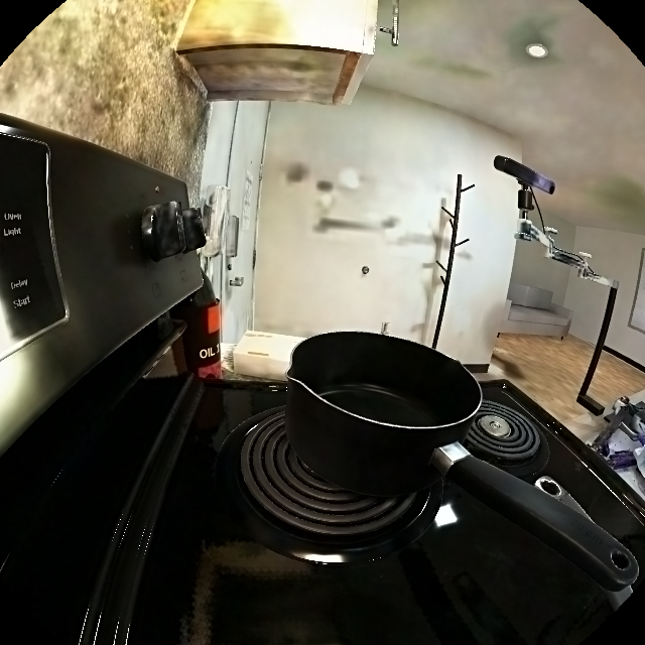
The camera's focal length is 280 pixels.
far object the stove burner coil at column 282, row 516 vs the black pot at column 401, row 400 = the black pot
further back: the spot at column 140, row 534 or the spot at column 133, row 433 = the spot at column 133, row 433
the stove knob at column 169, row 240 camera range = 20.7 cm
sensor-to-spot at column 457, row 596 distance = 12.6 cm
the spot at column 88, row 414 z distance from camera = 15.3 cm
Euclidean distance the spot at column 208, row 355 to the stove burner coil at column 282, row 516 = 29.6 cm
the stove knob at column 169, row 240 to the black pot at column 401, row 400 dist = 34.7 cm
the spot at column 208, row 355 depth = 42.5 cm
